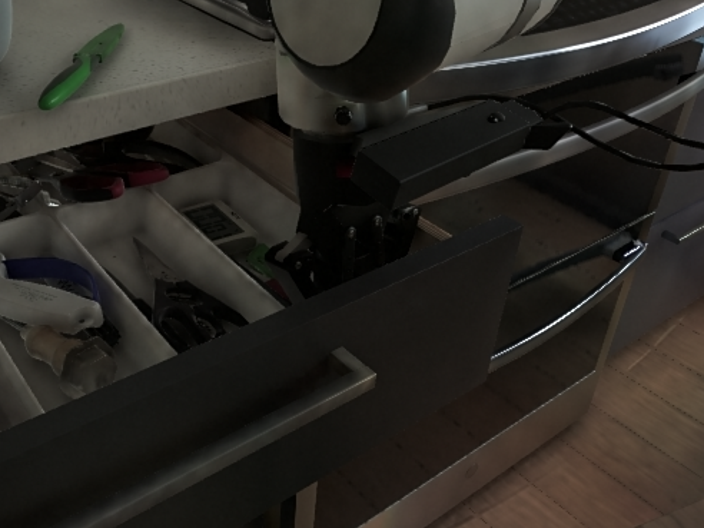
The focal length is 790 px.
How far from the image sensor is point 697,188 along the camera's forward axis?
1.617m

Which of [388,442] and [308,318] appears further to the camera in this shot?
[388,442]

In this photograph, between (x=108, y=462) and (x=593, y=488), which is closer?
(x=108, y=462)

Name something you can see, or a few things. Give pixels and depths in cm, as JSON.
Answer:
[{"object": "open drawer", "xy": [215, 438], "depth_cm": 45.7}, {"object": "black-handled scissors", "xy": [212, 309], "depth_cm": 61.9}, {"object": "utensil", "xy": [29, 192], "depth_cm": 66.2}]

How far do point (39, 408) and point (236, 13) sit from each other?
1.472 feet

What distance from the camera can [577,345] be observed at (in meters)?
1.417

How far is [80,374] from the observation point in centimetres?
52.0

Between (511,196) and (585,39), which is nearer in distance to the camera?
(585,39)

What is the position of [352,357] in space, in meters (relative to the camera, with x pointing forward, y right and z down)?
(0.491, 0.000, 0.057)

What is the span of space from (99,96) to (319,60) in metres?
0.308

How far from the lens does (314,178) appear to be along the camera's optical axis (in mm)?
522

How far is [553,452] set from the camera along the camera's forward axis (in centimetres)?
156.9

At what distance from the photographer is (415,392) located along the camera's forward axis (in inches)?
23.33

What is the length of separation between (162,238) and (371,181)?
12.29 inches

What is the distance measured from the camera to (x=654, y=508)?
1.481 metres

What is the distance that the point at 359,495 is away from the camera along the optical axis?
114.1cm

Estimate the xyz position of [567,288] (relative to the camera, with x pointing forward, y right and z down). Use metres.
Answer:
(1.275, 0.337, 0.038)

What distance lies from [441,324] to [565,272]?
72.5cm
